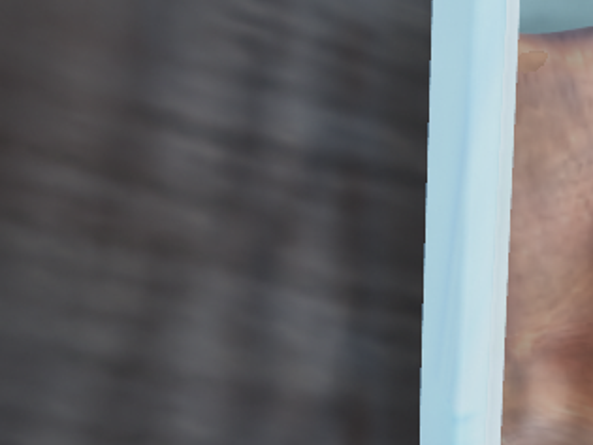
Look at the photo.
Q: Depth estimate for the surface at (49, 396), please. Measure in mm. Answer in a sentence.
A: The surface at (49, 396) is at a depth of 152 mm.
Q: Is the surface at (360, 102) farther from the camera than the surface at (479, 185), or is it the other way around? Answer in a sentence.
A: When the surface at (360, 102) and the surface at (479, 185) are compared by camera distance, the farther is the surface at (360, 102).
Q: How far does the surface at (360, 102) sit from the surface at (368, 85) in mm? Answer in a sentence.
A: Between the surface at (368, 85) and the surface at (360, 102), the distance is 2 mm.
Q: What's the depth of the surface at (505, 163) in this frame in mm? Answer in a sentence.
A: By my estimate, the surface at (505, 163) is 83 mm from the camera.
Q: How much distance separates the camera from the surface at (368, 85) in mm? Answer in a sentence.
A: Measured from the camera, the surface at (368, 85) is 151 mm away.
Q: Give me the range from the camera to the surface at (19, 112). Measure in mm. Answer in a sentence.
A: The surface at (19, 112) lies at roughly 143 mm from the camera.
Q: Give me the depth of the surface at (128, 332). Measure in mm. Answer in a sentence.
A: The z-distance from the camera to the surface at (128, 332) is 152 mm.
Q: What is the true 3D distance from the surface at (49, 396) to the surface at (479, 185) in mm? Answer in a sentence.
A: From the surface at (49, 396) to the surface at (479, 185) it is 92 mm.
